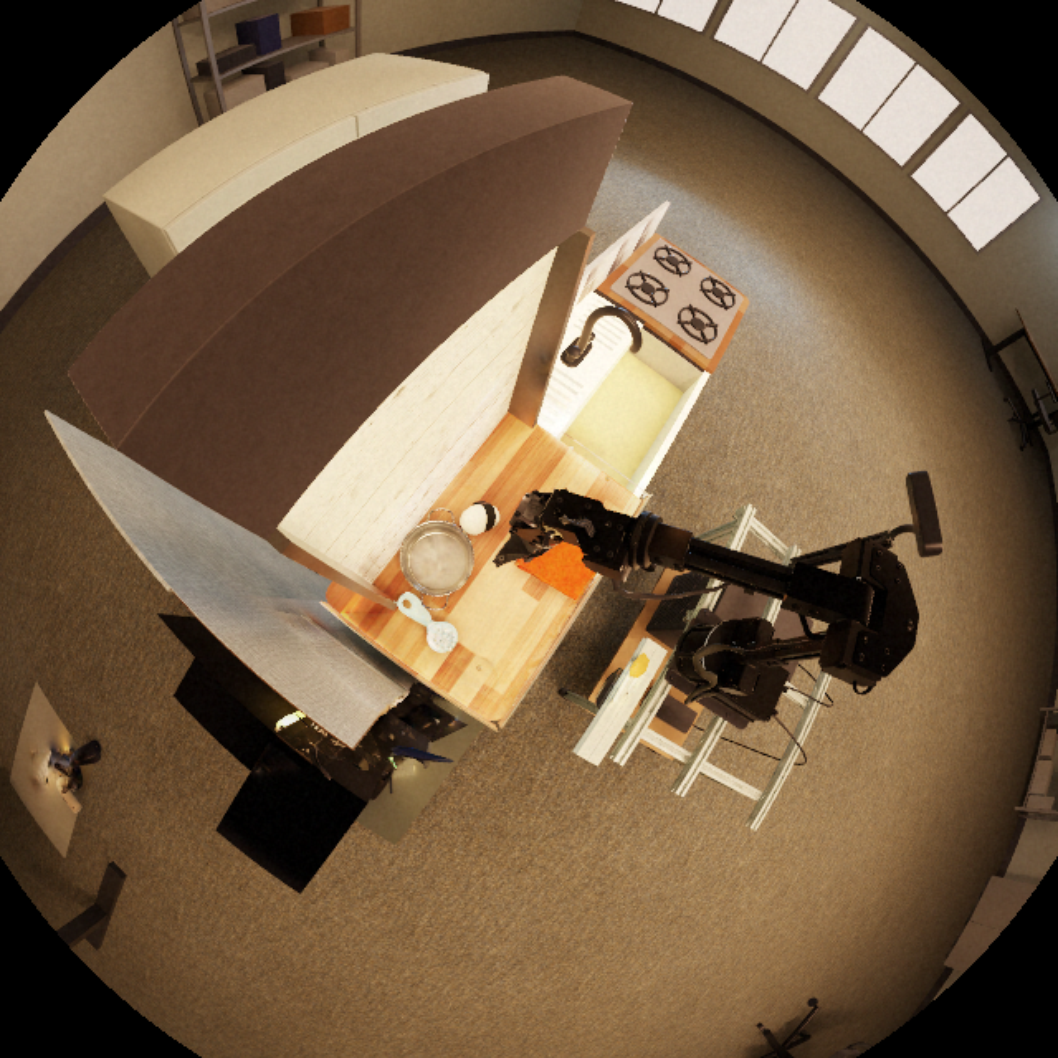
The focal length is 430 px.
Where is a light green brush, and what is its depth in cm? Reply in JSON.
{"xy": [440, 635], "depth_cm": 52.6}
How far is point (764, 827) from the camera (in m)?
1.050
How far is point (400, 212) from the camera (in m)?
0.127
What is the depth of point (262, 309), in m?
0.105
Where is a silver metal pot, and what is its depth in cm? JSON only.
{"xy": [430, 552], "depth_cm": 55.9}
